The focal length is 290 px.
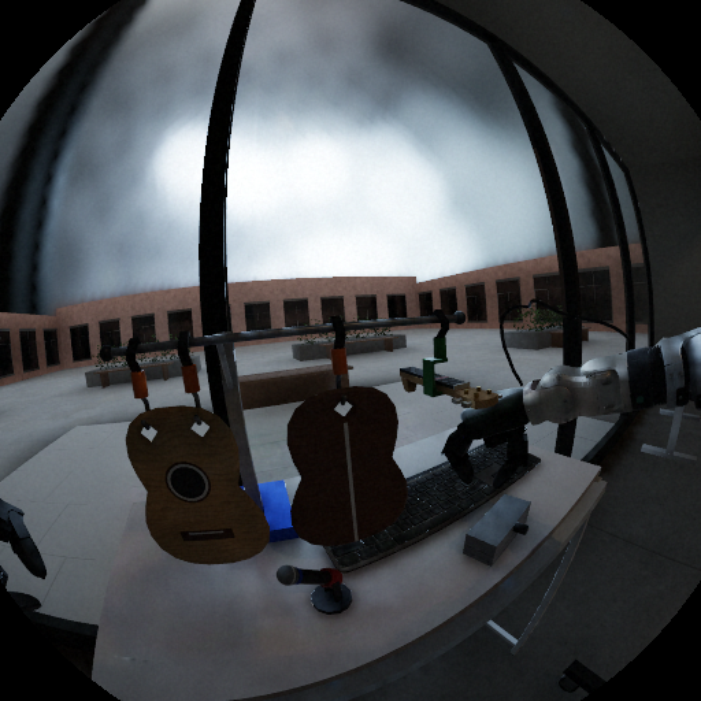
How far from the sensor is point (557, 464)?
0.42m

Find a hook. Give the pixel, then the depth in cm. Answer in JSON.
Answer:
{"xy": [189, 374], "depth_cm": 21.3}

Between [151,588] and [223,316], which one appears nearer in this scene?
[151,588]

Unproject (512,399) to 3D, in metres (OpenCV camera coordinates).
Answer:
(0.183, 0.055, 0.287)

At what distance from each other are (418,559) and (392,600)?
73mm

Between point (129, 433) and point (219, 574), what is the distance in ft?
0.72

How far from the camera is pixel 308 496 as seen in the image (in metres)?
0.26

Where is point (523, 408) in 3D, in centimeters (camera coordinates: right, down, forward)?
(19.1, 6.4, 27.5)

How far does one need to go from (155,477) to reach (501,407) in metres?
0.36

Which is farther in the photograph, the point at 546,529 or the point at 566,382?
the point at 546,529

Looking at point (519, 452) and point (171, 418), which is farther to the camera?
point (519, 452)

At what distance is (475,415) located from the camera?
0.31 meters

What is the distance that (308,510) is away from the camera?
0.856 feet

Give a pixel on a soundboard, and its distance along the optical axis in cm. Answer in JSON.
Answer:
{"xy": [193, 477], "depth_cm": 22.1}

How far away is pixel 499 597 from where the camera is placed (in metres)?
0.21

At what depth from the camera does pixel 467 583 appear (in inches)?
9.07

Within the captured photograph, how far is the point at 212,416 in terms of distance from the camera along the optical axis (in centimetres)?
22.5

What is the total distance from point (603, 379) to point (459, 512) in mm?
272

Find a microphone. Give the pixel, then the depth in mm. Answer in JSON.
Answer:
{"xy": [300, 575], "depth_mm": 202}

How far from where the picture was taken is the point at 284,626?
0.634 feet

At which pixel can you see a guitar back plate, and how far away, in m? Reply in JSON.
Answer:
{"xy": [356, 485], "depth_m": 0.275}
